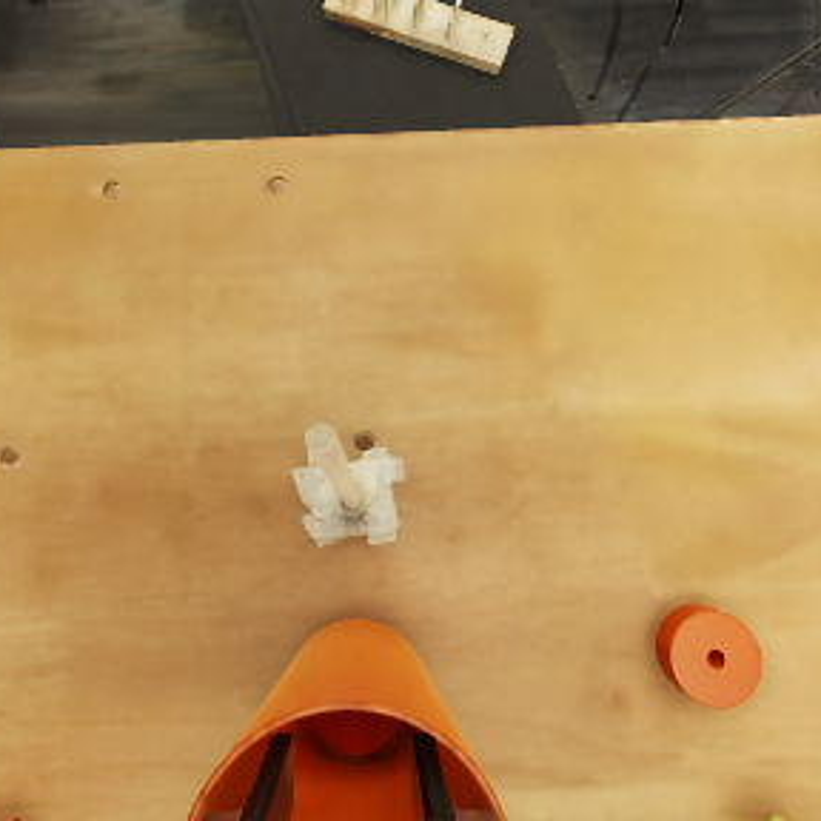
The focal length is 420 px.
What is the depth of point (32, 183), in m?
0.207
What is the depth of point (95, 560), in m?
0.183
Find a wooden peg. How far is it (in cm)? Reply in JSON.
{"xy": [369, 497], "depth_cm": 18.3}
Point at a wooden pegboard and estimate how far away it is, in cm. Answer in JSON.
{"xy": [426, 35], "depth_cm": 48.2}
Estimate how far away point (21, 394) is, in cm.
19.3
